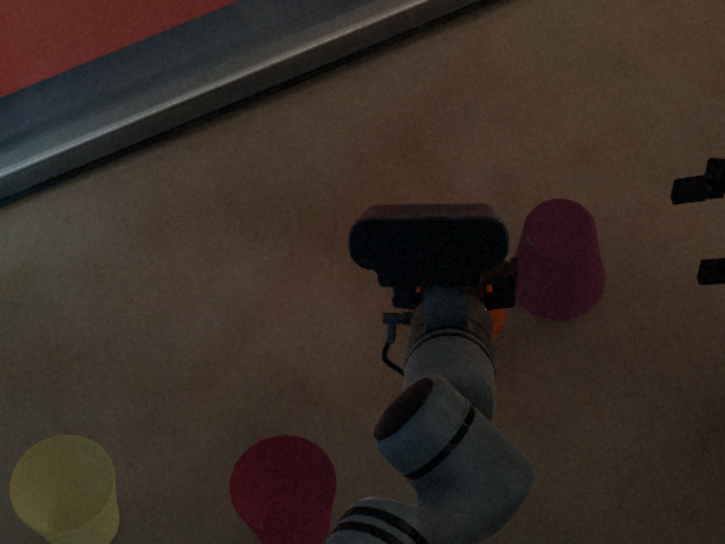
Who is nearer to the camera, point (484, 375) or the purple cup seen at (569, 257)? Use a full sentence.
Looking at point (484, 375) and the purple cup seen at (569, 257), what sits nearer the lens is point (484, 375).
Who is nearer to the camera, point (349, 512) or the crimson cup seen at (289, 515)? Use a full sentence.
Looking at point (349, 512) and the crimson cup seen at (289, 515), what sits nearer the lens is point (349, 512).
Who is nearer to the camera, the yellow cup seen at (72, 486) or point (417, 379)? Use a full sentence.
Looking at the yellow cup seen at (72, 486) and point (417, 379), what sits nearer the lens is point (417, 379).
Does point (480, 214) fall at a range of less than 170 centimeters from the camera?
Yes.
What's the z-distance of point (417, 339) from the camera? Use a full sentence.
In this image, the depth of point (417, 339) is roughly 114.1 centimeters.
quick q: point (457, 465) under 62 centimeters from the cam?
No.
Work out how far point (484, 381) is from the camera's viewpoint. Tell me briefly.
The camera depth at point (484, 381) is 108.5 centimeters.
